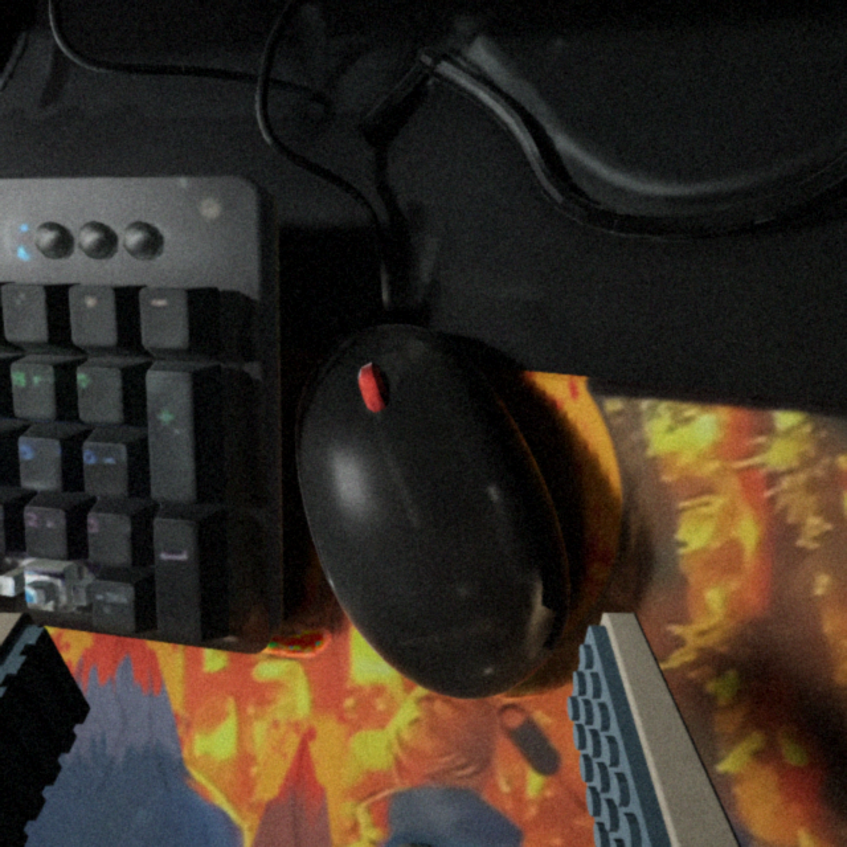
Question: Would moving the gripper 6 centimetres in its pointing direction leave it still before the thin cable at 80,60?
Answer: yes

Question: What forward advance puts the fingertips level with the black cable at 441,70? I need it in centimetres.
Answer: That'd be 14.5 centimetres.

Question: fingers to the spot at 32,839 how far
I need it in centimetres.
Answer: My estimate: 18.3 centimetres.

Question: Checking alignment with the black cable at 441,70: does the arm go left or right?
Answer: Right, judging by the image.

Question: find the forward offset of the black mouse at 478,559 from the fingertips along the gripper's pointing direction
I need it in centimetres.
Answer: 4.0 centimetres more.

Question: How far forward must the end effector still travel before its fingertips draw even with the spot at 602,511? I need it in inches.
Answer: The spot at 602,511: 2.5 inches.

